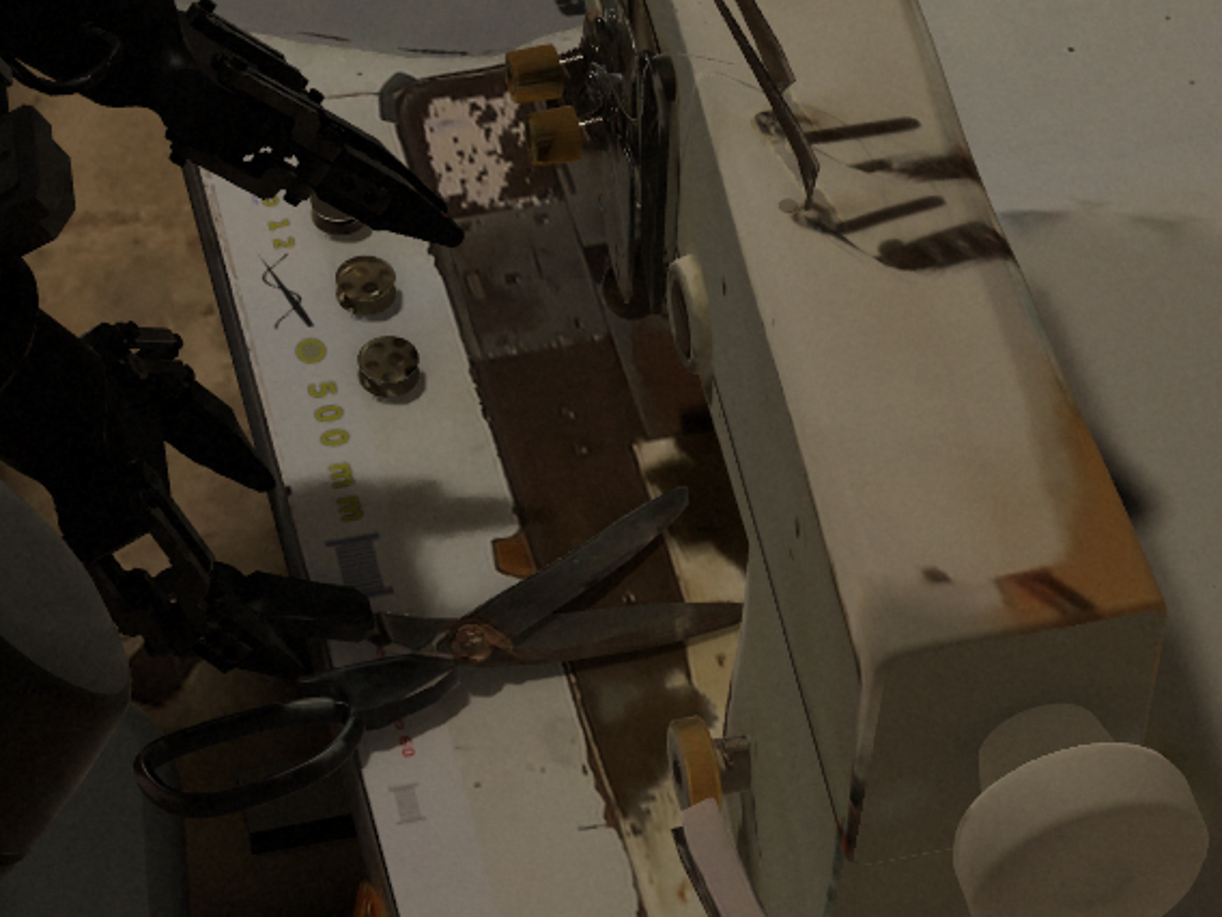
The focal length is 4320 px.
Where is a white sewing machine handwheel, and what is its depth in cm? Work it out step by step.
Position in the image: (1050, 769)
Edges: (966, 810), (1198, 810)
Span in the image = 1198 - 966 = 232 px
Real span ~ 7.1 cm
Depth = focal length * real span / span in the image = 4320 * 7.1 / 232 = 132.2 cm
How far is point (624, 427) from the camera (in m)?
1.698
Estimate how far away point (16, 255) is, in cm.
139.1
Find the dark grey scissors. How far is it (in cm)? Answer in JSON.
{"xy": [508, 636], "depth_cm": 161.1}
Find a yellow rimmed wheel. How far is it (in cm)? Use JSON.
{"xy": [695, 780], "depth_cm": 150.8}
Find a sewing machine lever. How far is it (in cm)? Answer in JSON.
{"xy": [708, 859], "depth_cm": 146.4}
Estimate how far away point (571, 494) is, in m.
1.673
